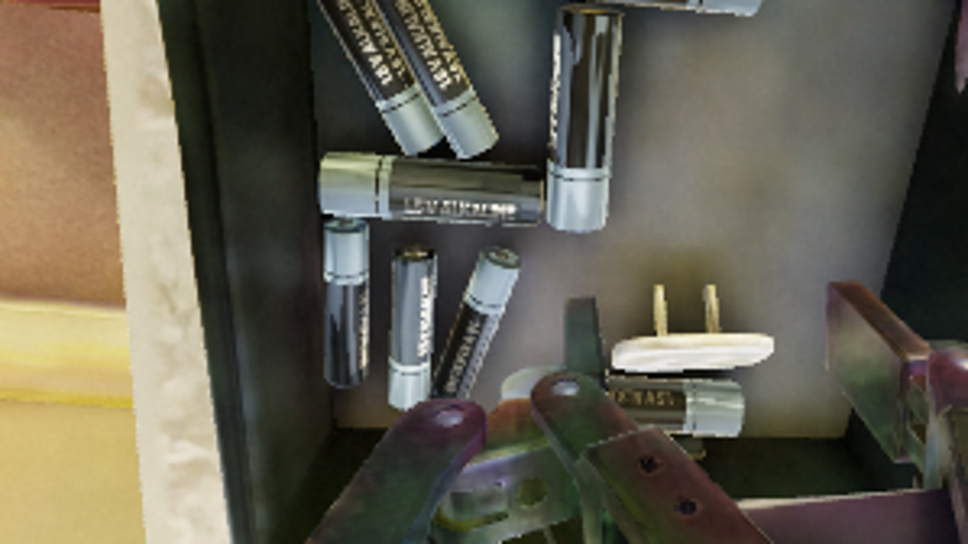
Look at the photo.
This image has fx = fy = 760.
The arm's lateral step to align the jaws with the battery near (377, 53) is 7.2 centimetres to the left.
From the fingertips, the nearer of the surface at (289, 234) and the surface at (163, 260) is the surface at (289, 234).
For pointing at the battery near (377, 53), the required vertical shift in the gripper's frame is up.
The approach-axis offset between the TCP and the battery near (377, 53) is 0.8 centimetres.
